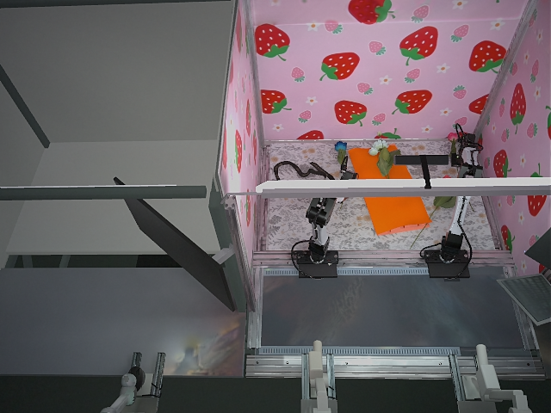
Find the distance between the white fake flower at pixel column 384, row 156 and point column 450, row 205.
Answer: 1.4 feet
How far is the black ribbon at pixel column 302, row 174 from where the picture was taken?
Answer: 8.7 feet
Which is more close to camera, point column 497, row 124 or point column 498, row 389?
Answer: point column 498, row 389
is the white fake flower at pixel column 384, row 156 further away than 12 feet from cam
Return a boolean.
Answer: false
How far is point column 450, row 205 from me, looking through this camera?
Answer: 8.1 feet
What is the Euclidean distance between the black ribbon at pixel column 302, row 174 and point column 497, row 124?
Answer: 3.4 feet
